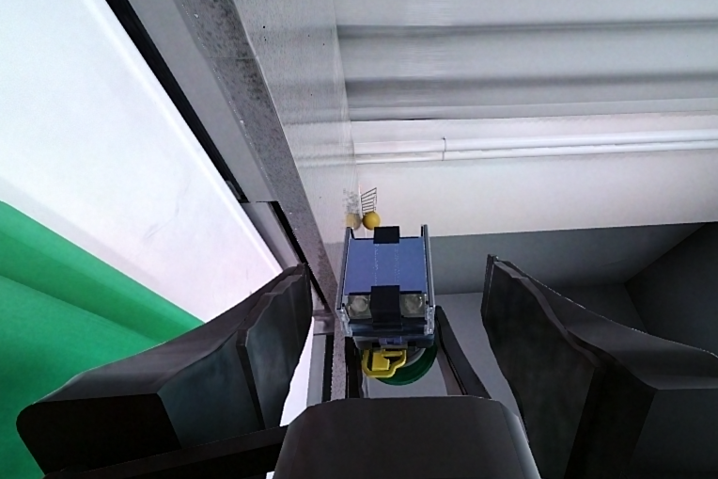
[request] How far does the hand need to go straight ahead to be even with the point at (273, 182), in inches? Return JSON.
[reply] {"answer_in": 11.5}
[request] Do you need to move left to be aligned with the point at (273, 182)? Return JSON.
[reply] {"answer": true}
